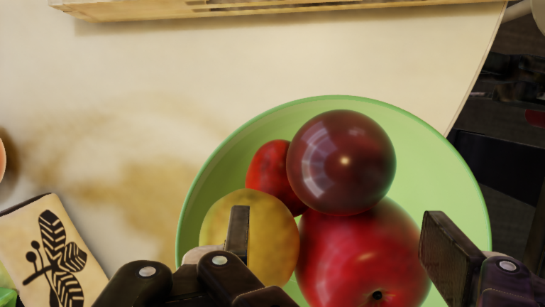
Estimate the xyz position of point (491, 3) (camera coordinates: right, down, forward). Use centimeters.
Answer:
(13.9, -9.5, 27.7)

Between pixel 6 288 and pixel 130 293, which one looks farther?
pixel 6 288

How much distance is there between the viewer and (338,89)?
0.926 ft

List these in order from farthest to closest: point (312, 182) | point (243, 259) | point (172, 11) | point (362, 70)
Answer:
point (362, 70)
point (172, 11)
point (312, 182)
point (243, 259)

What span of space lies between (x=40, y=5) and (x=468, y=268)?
27.9 centimetres

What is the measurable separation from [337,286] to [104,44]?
0.202 meters

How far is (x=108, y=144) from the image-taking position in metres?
0.284

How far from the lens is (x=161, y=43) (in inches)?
10.89

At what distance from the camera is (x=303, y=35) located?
27.7 centimetres

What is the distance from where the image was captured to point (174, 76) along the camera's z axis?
279 millimetres

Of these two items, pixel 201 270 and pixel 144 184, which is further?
pixel 144 184

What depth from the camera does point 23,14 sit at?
27.3cm

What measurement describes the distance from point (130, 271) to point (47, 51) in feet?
0.716

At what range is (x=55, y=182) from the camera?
0.942 ft

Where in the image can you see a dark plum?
[333,175]

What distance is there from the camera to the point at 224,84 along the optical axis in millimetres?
281

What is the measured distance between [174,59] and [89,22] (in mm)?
57

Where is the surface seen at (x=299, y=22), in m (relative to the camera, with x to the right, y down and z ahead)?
(0.017, -0.083, 0.276)
